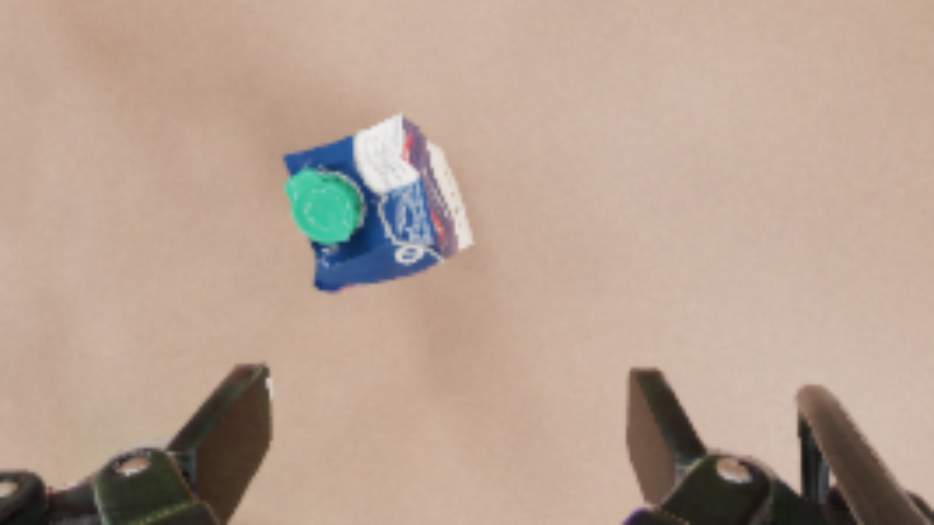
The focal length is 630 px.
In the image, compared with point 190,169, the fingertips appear lower.
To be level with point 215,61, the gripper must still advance 36.1cm.
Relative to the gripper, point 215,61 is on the left.
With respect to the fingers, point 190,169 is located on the left.
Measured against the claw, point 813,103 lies right.
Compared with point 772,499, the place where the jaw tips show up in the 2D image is higher.
